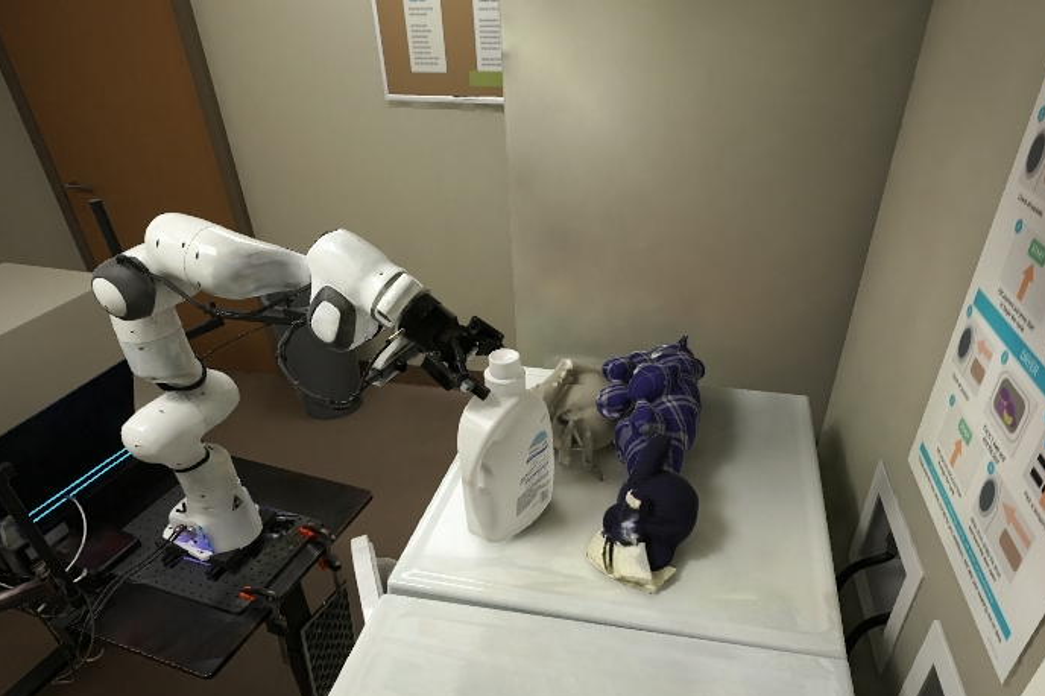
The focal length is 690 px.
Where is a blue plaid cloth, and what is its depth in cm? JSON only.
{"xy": [673, 370], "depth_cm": 125.3}
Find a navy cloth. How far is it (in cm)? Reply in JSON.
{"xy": [658, 517], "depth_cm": 103.4}
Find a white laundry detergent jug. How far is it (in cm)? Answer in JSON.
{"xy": [511, 459], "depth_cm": 104.0}
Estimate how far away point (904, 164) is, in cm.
121.5
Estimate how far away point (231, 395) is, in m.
1.462
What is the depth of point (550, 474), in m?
1.158
